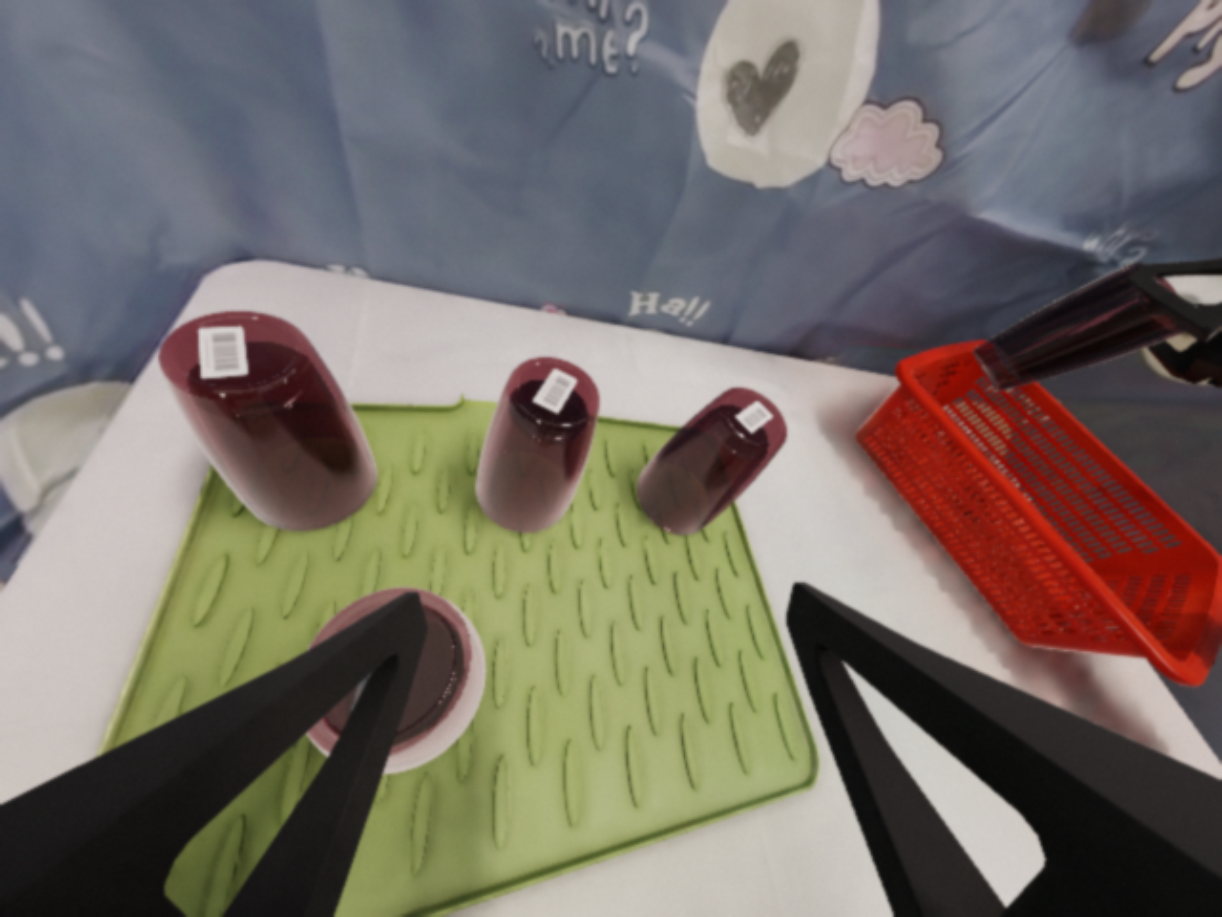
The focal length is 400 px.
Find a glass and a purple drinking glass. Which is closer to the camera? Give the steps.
Glass: pixel (1089, 314), depth ≈ 36.6 cm
Purple drinking glass: pixel (298, 432), depth ≈ 19.7 cm
Compare the depths: 19.7 < 36.6
Closer: purple drinking glass
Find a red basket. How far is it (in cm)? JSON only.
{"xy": [965, 518], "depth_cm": 42.3}
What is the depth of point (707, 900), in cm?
23.2
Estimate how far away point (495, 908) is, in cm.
20.4
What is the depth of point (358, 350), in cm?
35.0
